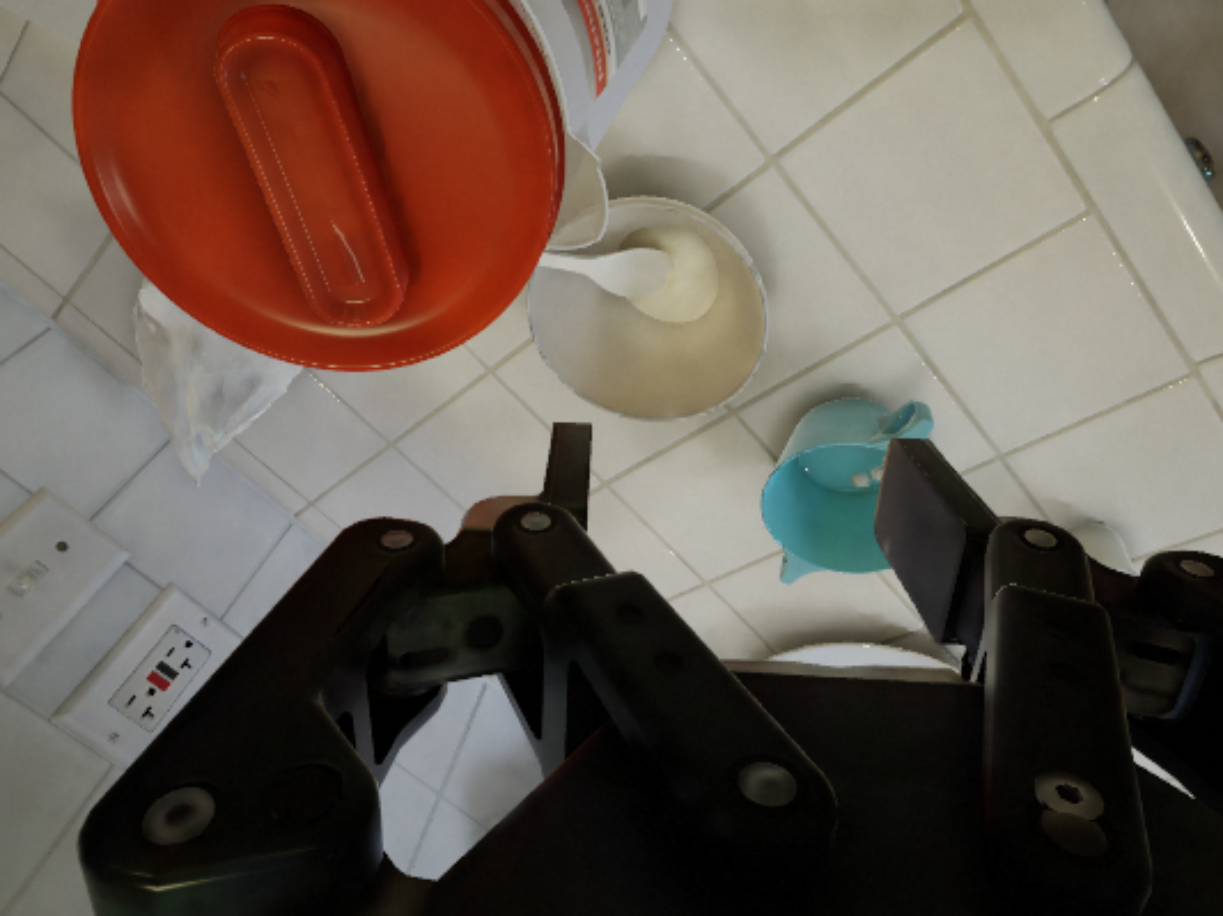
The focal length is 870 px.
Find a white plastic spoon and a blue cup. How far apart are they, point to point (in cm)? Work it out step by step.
White plastic spoon: pixel (613, 267), depth ≈ 47.0 cm
Blue cup: pixel (815, 492), depth ≈ 54.3 cm
Difference across the image ≈ 17.7 cm
Depth difference = 54.3 - 47.0 = 7.3 cm
Distance = sqrt(difference across the image^2 + depth difference^2) = sqrt(17.7^2 + 7.3^2) = 19.1 cm
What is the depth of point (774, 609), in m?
0.640
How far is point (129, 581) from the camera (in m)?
0.596
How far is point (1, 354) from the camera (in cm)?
60.0
